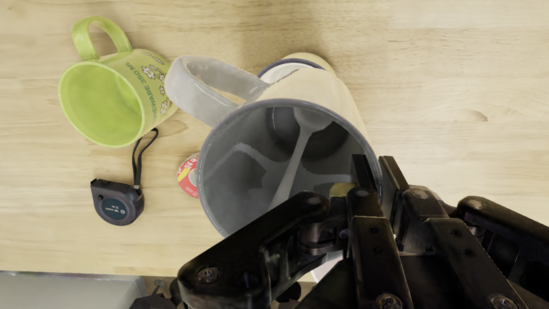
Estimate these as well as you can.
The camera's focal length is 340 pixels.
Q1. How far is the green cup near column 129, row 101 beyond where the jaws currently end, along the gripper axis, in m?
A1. 0.265 m.

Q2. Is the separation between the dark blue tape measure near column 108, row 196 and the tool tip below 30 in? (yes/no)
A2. Yes.

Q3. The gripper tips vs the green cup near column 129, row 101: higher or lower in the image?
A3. Lower.

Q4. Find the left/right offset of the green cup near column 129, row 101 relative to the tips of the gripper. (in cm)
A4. Left by 25.4 cm.

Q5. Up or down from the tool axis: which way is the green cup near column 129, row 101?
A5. Down.

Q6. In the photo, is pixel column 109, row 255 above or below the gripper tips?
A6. Below.

